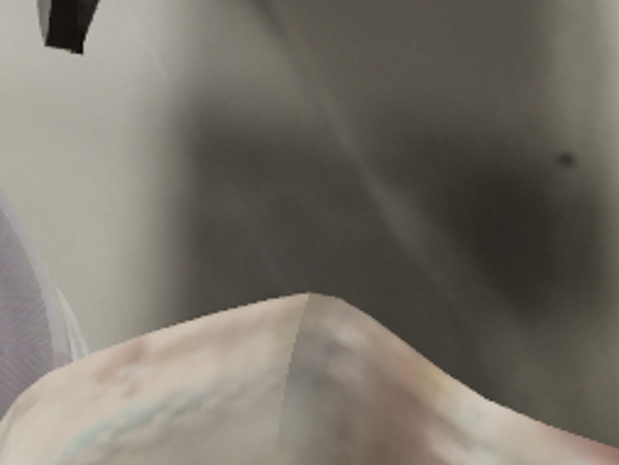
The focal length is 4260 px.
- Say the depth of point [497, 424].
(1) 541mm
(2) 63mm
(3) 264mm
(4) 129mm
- (1) 541mm
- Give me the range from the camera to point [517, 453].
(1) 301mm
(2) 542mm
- (2) 542mm
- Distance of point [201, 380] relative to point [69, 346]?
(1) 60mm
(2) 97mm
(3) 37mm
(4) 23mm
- (1) 60mm
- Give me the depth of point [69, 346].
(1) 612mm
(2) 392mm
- (1) 612mm
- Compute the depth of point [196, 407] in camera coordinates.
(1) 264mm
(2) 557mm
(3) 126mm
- (2) 557mm
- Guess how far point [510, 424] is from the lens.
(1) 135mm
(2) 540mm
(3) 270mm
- (2) 540mm
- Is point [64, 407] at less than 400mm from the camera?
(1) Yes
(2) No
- (2) No
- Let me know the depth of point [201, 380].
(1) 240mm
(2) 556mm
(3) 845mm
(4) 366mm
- (2) 556mm
